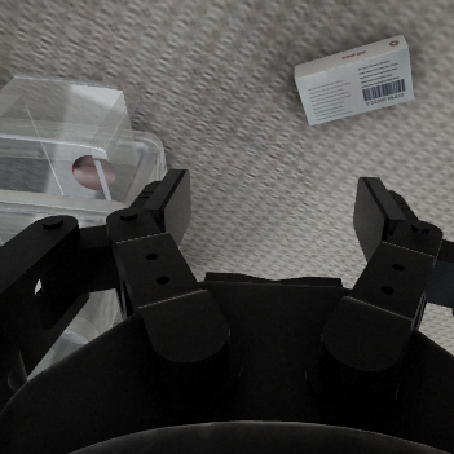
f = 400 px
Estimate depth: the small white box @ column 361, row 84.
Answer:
Roughly 20.4 cm.
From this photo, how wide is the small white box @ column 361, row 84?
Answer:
Roughly 3.3 cm.
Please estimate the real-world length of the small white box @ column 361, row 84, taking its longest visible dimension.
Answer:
Roughly 5.5 cm.
